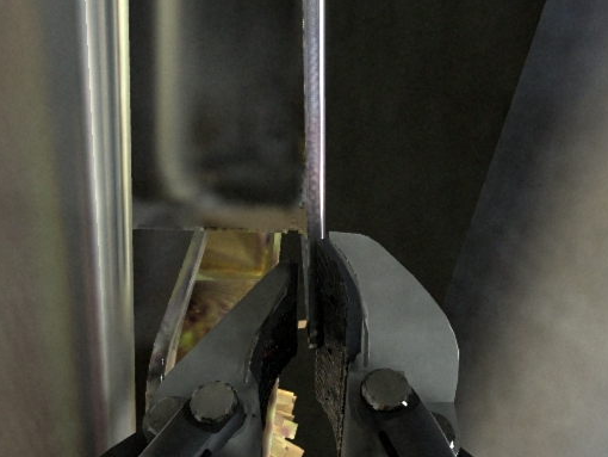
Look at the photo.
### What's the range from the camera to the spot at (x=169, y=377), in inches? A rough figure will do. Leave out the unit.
4

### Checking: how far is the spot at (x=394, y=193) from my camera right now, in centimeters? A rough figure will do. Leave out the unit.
56

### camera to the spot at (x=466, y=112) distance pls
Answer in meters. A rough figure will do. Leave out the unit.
0.52

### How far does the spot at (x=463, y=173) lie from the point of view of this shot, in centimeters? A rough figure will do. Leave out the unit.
55

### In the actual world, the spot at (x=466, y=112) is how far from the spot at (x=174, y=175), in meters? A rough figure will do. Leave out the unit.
0.47

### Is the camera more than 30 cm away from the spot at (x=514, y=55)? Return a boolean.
true

